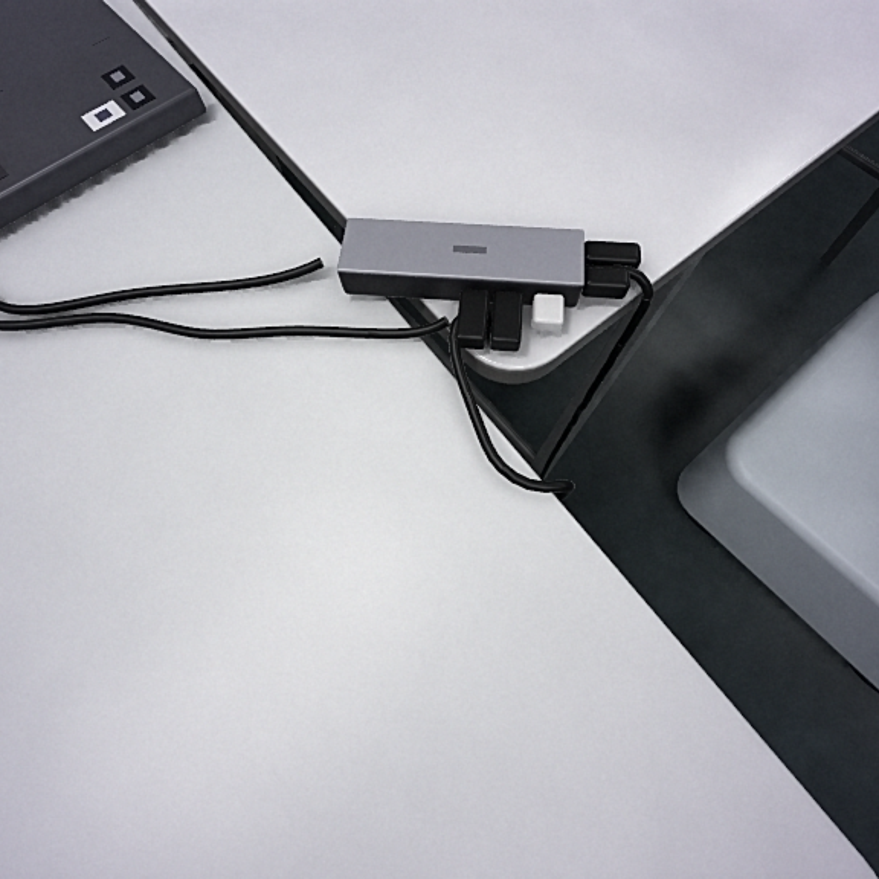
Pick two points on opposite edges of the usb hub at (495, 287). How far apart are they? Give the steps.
Physical span ≈ 13.6 cm
Opposite edges: (340, 280), (625, 294)
Span in pixels = √((625 - 340)² + (294 - 280)²) = 285 px
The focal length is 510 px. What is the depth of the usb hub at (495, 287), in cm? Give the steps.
Depth = focal length · physical span / span in pixels = 510 · 13.6 / 285 = 24.3 cm
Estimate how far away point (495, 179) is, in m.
0.283
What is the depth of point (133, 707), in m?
0.195
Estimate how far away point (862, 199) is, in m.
1.228
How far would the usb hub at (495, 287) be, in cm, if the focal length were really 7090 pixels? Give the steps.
Depth = focal length · physical span / span in pixels = 7090 · 13.6 / 285 = 338.3 cm
